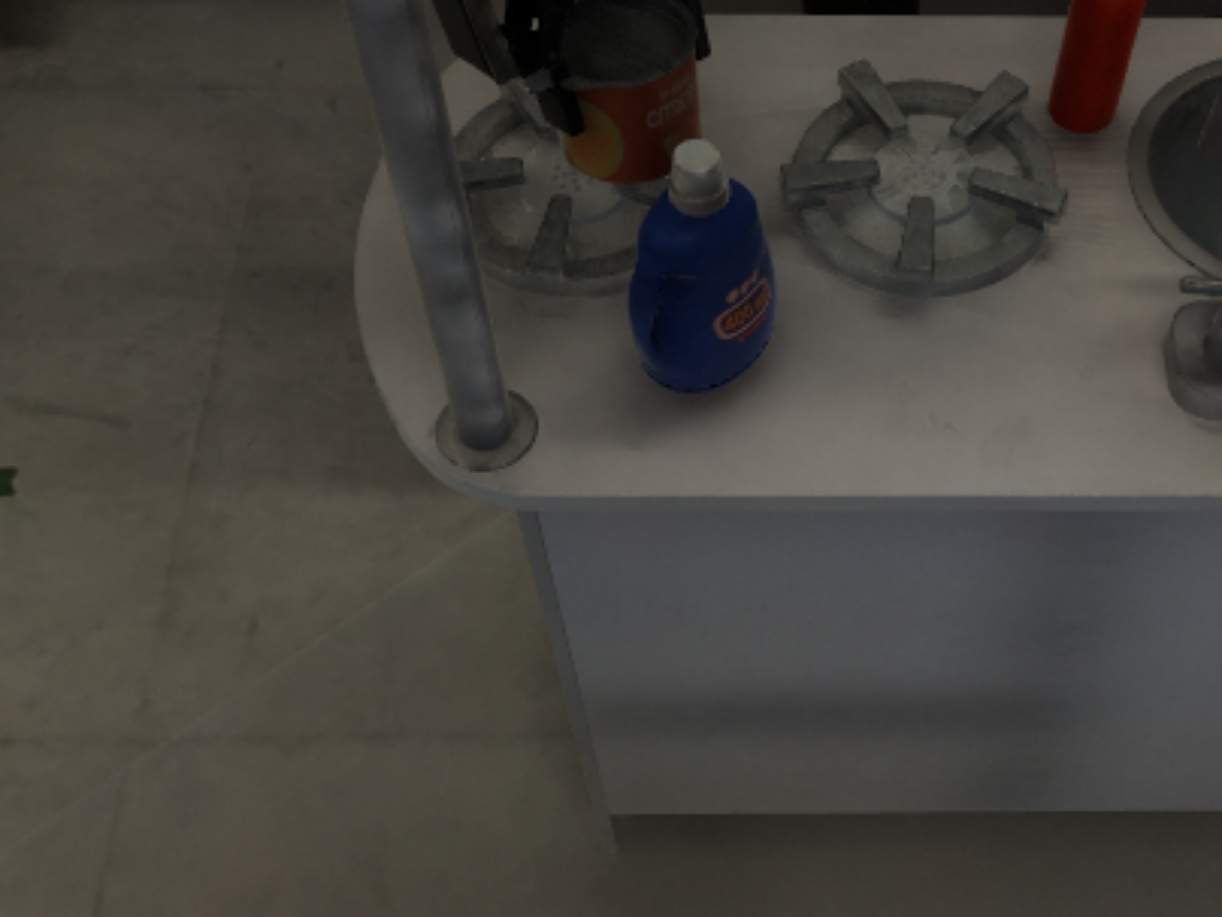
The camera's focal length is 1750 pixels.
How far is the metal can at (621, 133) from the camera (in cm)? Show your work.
Physical size: about 6.2 cm
Edges: (565, 154), (698, 106)
Size in the image = sqrt((698 - 565)^2 + (154 - 106)^2) = 141 px
Depth = focal length * physical size / size in the image = 1750 * 6.2 / 141 = 77.0 cm
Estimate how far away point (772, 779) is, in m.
1.05
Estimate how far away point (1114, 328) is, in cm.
82.4
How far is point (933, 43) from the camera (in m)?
0.92
